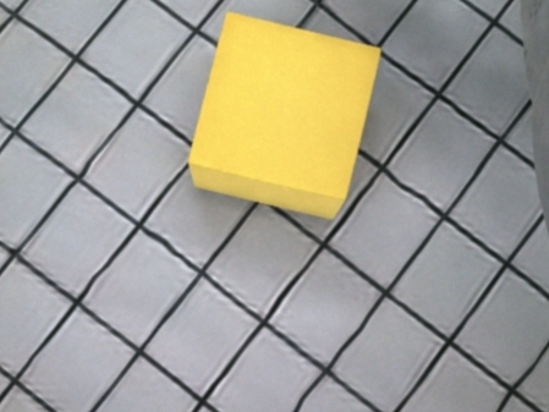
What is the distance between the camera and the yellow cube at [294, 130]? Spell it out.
Five hundred twenty-two millimetres

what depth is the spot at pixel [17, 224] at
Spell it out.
Five hundred eighty-two millimetres

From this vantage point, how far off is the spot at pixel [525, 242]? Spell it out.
Five hundred eighty-seven millimetres

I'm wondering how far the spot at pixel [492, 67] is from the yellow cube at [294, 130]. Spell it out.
One hundred thirty-two millimetres

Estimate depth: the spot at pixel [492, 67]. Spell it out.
Six hundred millimetres

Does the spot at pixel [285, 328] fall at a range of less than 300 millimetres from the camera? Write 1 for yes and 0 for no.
0

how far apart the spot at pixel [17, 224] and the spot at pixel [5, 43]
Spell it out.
Ninety-one millimetres

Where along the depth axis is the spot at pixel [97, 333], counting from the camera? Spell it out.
Five hundred seventy-five millimetres

